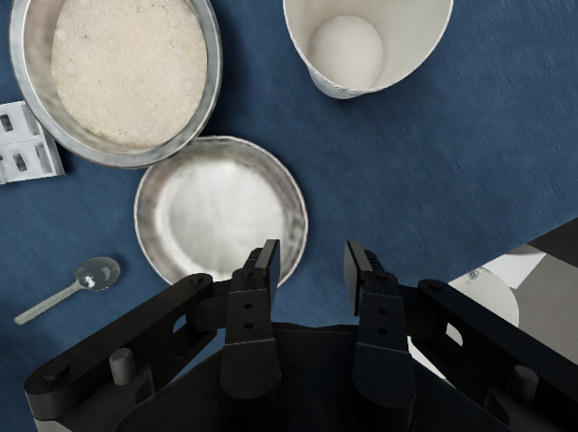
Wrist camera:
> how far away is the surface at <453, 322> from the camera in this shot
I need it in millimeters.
Roughly 90 mm from the viewpoint.
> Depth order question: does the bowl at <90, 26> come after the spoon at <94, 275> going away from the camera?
no
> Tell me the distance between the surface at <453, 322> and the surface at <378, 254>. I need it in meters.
It's about 0.151 m.
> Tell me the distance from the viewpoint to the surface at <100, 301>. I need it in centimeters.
About 27.0 cm from the camera.
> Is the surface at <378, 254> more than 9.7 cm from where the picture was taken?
yes
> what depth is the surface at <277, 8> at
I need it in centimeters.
Somewhere near 20.0 cm.
